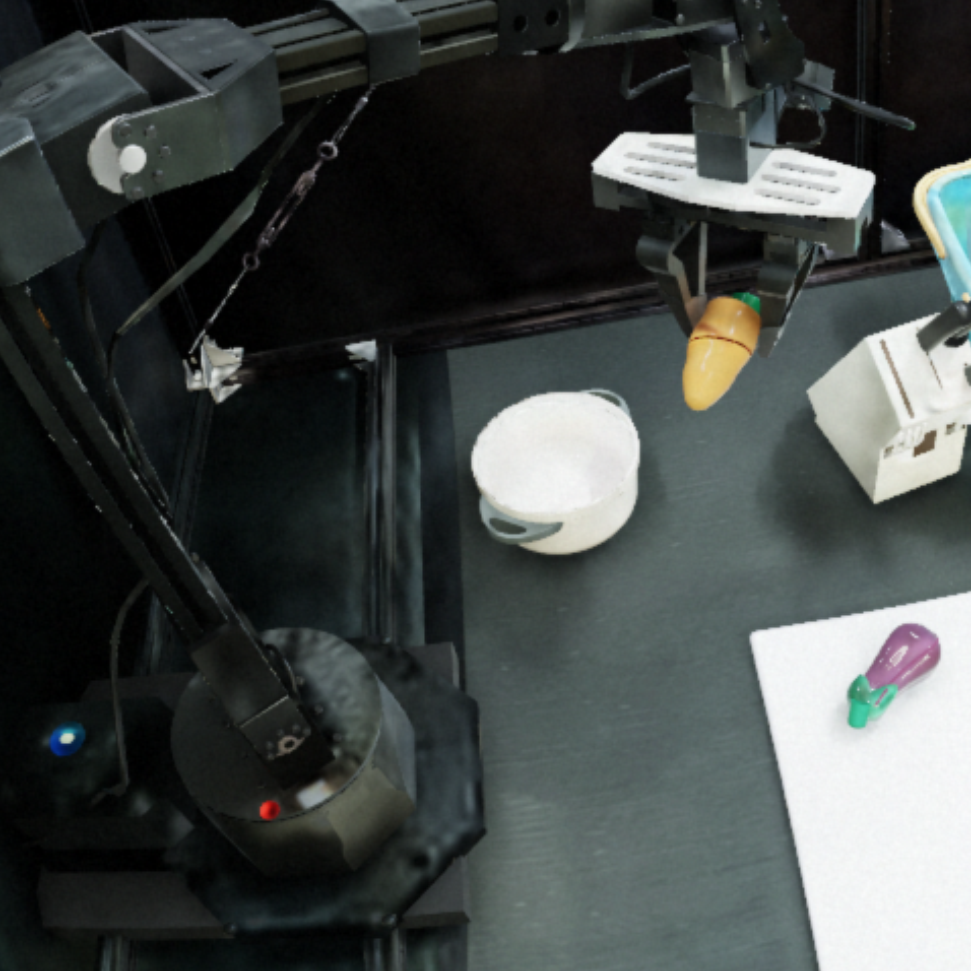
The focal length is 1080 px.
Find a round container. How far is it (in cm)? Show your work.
Position in the image: (579, 484)
Endpoints: (479, 487), (639, 458)
Span in pixels = √((639 - 479)² + (487 - 458)²) = 163 px
Real span ≈ 11.7 cm
Depth = focal length · real span / span in pixels = 1080 · 11.7 / 163 = 77.5 cm
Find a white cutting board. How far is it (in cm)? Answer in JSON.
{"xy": [969, 817], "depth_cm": 55.0}
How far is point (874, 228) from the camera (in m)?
0.899
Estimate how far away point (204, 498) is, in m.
0.850
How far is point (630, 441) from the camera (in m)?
0.765
